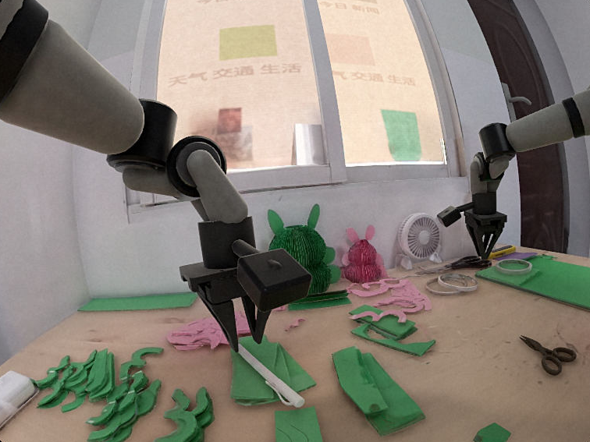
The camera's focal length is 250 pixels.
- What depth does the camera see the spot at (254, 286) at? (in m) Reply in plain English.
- Depth: 0.163 meters.
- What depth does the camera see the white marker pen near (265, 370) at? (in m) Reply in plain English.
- Depth: 0.228 meters.
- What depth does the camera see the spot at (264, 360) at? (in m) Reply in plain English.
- Depth: 0.261 meters.
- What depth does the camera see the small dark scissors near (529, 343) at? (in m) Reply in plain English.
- Depth: 0.177 meters.
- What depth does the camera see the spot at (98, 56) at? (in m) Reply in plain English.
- Depth: 0.455 meters.
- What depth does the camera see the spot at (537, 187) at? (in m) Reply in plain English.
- Depth: 0.737 meters.
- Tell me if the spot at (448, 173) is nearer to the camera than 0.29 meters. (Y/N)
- N
